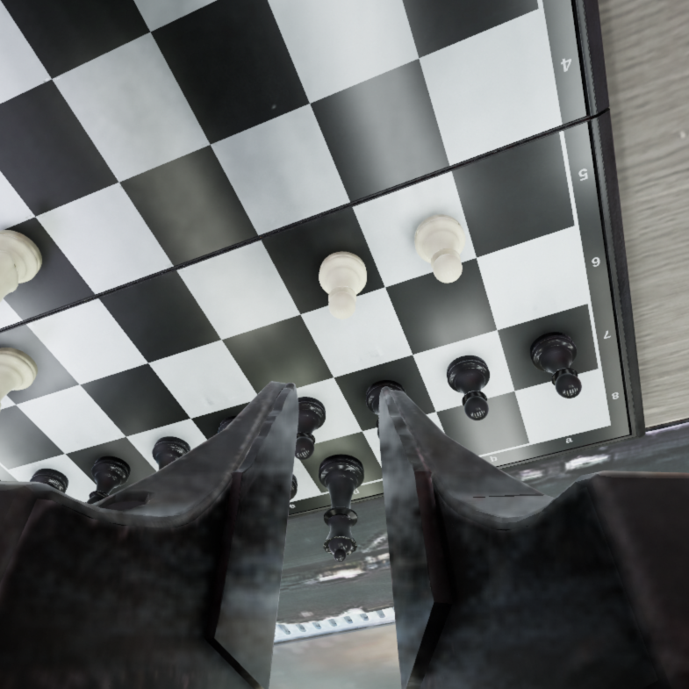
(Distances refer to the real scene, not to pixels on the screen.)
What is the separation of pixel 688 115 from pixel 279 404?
0.155 meters

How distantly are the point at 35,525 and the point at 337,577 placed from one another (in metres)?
0.321

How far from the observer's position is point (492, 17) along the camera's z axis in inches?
5.52

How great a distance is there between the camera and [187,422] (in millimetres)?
232

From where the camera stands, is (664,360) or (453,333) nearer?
(453,333)

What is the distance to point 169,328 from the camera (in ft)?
0.663

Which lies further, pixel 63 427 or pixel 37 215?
pixel 63 427

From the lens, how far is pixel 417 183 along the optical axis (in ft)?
0.549

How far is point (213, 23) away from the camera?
141 mm

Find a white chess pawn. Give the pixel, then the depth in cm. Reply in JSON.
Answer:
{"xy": [349, 273], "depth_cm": 17.8}

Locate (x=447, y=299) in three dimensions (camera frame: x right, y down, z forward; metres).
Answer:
(0.035, -0.016, 0.193)

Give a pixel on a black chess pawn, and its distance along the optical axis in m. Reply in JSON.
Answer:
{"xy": [546, 353], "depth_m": 0.199}

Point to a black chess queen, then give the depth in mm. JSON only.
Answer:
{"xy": [341, 470], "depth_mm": 239}

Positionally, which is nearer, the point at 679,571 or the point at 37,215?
the point at 679,571

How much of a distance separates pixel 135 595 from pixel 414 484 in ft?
0.160

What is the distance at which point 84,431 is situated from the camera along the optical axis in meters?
0.236

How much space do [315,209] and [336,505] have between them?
12.2cm

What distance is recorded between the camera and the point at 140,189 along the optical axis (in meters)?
0.169

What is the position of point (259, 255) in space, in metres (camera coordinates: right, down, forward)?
(-0.028, -0.029, 0.183)

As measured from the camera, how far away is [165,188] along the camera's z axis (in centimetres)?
16.9
